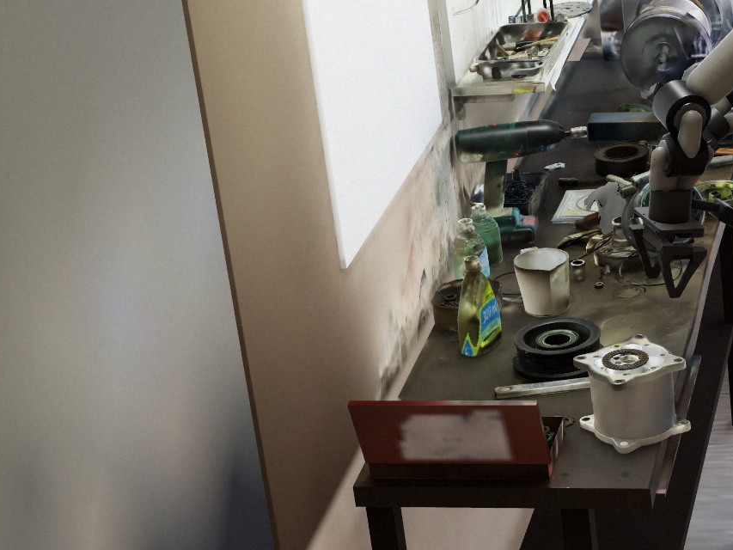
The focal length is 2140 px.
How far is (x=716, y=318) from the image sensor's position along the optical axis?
4.828 meters

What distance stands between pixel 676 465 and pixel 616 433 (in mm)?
1254

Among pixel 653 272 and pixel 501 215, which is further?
pixel 501 215

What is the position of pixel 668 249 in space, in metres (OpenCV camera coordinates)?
(0.403, -0.034, 2.854)

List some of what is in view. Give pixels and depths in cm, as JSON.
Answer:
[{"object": "yellow green bottle", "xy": [485, 317], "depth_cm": 332.7}, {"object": "red box", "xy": [428, 443], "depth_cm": 293.9}, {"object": "white measuring jug", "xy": [544, 284], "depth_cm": 341.5}, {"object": "cordless drill", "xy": [535, 136], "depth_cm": 367.1}]

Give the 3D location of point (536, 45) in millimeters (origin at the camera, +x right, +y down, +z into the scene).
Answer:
(303, -408, 3807)

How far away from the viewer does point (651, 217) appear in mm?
2895

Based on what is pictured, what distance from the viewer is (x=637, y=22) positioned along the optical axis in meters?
4.240

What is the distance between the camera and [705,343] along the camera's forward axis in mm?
4715

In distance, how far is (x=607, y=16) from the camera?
4.611m

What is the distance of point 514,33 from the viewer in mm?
3863

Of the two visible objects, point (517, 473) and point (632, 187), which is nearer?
point (517, 473)

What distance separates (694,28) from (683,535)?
3.289ft

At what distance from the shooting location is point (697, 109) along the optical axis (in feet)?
9.227

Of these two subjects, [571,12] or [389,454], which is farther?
[571,12]

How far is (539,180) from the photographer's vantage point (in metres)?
3.924

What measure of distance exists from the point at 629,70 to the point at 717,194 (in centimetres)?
58.7

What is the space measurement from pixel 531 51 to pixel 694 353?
113.8cm
